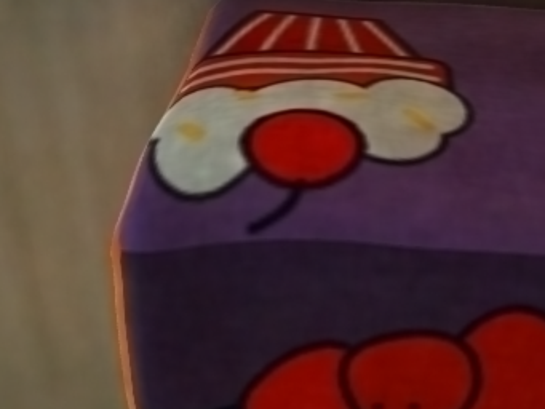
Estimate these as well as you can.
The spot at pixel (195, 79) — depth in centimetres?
13.9 cm.
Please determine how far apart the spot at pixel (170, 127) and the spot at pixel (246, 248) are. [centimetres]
2.3 cm.
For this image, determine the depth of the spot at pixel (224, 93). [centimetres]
13.0 cm.
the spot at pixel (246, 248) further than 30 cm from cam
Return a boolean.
False
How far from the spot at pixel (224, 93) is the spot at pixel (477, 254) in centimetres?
4.4 cm.
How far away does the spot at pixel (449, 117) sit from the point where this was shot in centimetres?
12.2 cm.
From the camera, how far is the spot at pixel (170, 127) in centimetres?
12.3 cm.
